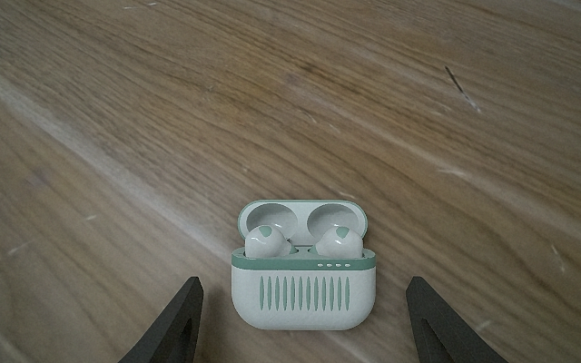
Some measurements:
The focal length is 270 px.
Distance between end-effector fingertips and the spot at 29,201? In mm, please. 152 mm.
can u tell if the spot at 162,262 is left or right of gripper Left.
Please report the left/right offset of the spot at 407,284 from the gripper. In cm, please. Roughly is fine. Right by 5 cm.
